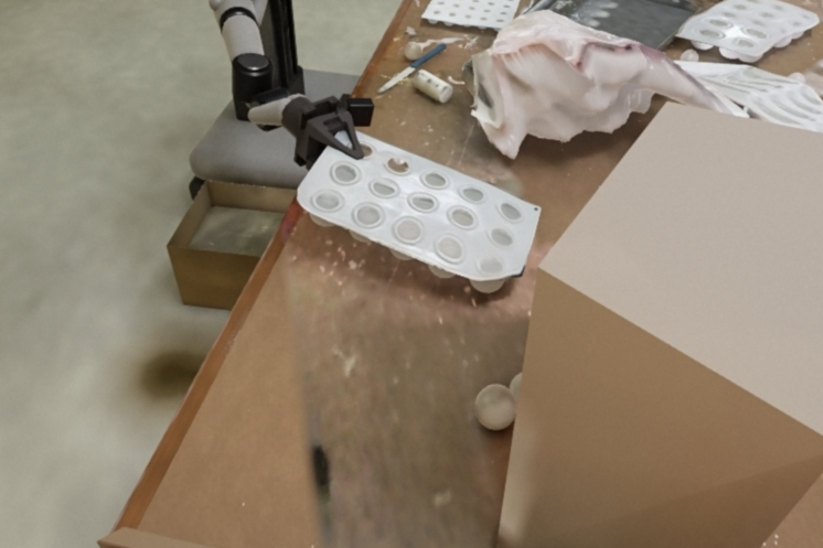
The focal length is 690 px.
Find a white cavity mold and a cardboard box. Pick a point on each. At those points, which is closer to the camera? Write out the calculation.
White cavity mold: pixel (427, 203), depth ≈ 93.0 cm
Cardboard box: pixel (671, 442), depth ≈ 46.8 cm
Compare the depths: 46.8 < 93.0
Answer: cardboard box
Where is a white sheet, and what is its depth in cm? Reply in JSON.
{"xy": [476, 7], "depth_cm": 150.6}
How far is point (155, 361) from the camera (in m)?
1.401
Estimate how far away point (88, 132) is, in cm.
200.2
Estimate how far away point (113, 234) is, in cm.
168.1
